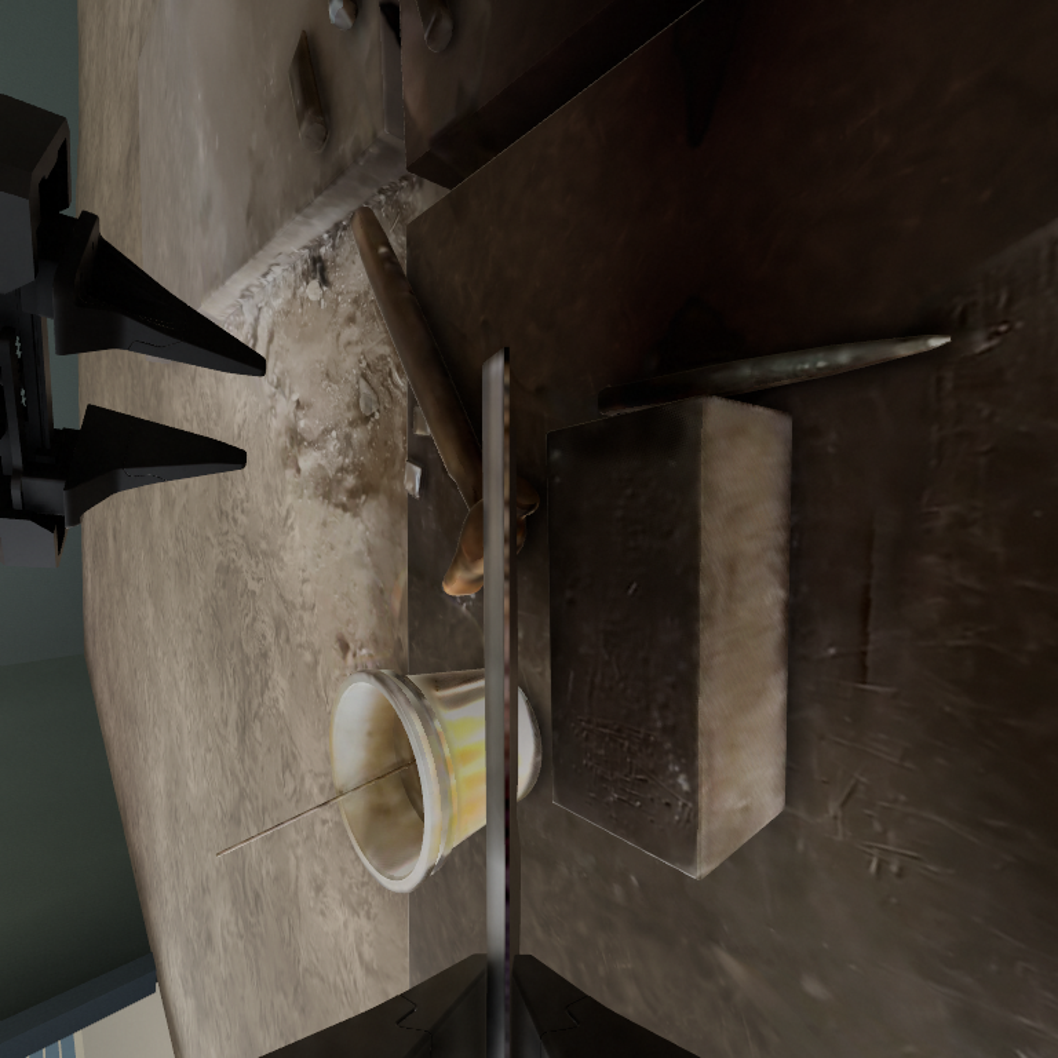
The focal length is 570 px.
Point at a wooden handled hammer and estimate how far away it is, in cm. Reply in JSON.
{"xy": [411, 339], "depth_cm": 37.3}
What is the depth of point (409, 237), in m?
0.410
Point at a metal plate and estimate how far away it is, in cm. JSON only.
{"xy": [502, 723], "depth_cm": 8.7}
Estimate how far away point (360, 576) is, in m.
0.580
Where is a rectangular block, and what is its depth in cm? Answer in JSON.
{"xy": [642, 671], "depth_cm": 19.4}
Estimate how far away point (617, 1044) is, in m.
0.071
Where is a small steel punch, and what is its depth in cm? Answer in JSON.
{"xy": [763, 375], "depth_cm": 21.3}
